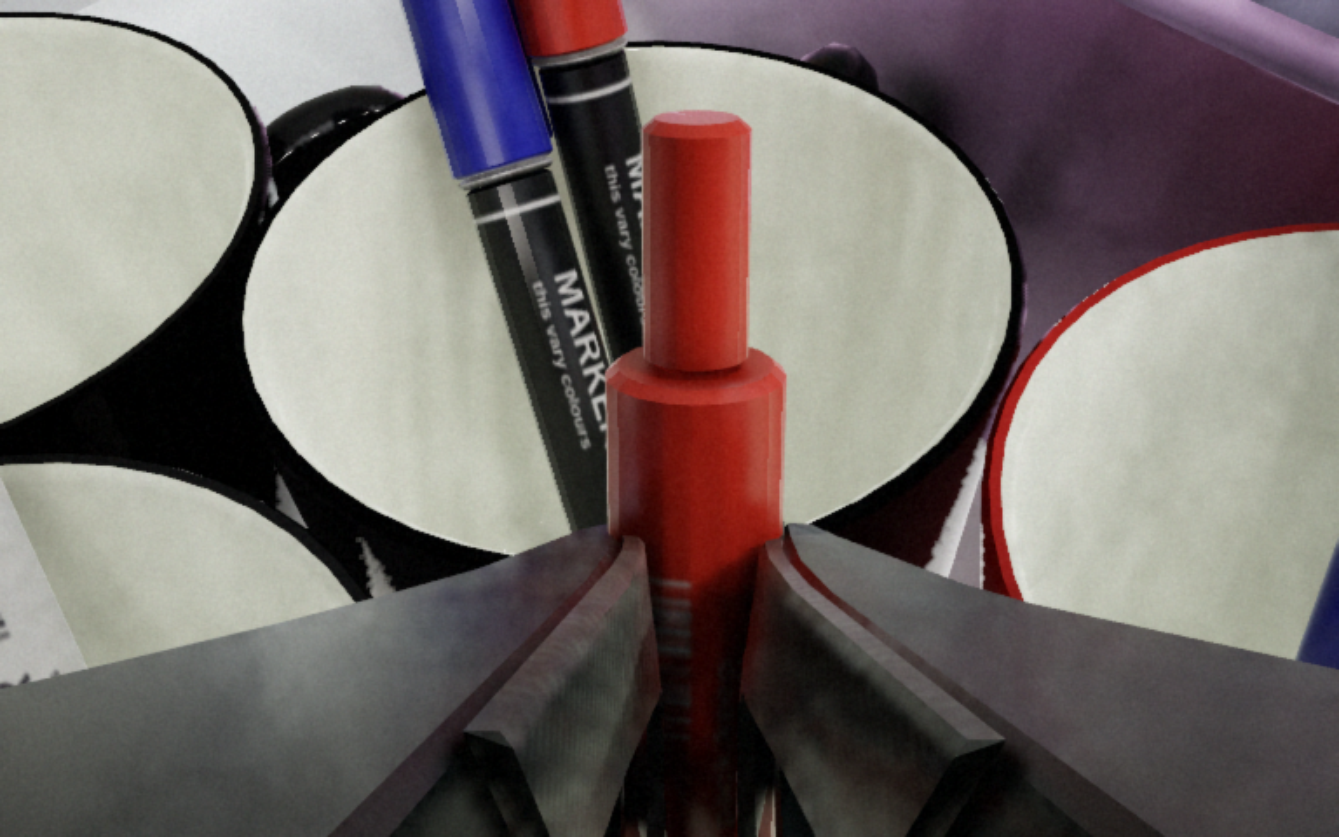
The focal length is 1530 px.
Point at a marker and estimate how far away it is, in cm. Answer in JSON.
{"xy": [567, 321], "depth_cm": 20.1}
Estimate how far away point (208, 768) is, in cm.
3.2
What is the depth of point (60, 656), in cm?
15.6
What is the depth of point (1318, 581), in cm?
21.5
